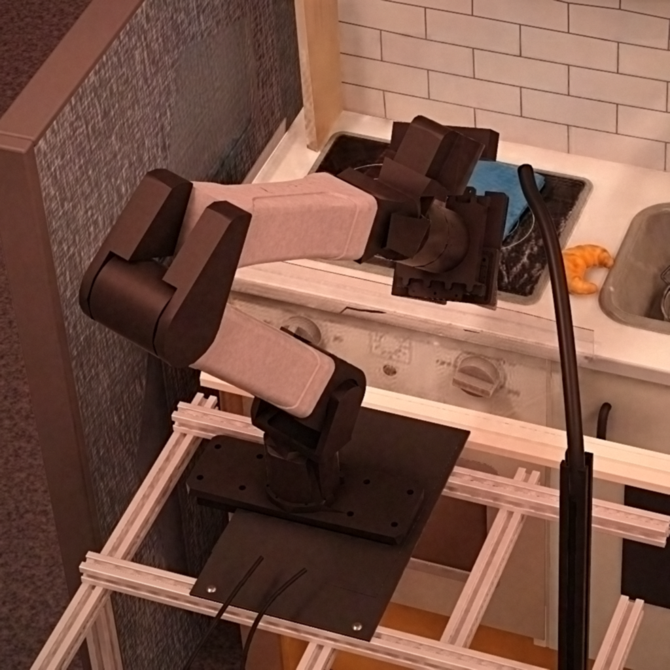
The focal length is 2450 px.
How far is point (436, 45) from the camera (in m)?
2.440
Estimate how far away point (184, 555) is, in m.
2.735
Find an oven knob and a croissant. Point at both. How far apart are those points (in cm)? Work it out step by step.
Oven knob: at (481, 373), depth ≈ 230.9 cm
Croissant: at (574, 262), depth ≈ 231.0 cm
Difference across the image ≈ 13.6 cm
Depth difference = 231.0 - 230.9 = 0.1 cm
Distance = √(difference across the image² + depth difference²) = √(13.6² + 0.1²) = 13.6 cm
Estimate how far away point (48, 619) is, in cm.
289.5
